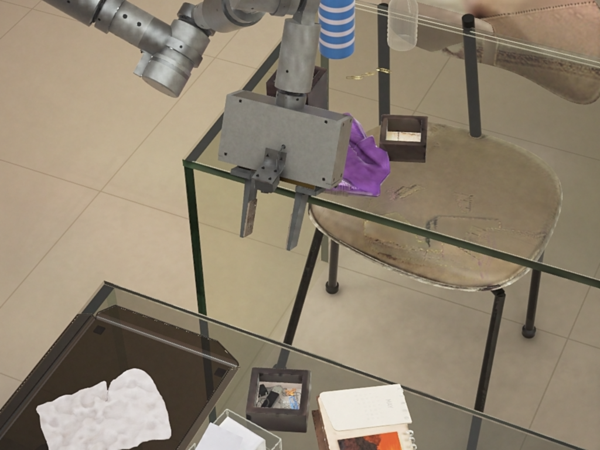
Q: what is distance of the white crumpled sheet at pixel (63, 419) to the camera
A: 5.8 ft.
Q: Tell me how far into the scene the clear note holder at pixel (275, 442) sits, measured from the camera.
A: I'd estimate 5.6 ft.
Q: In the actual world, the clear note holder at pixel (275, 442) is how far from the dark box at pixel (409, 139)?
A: It's about 2.2 ft.
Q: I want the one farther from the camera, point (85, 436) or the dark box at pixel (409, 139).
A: Farther: the dark box at pixel (409, 139)
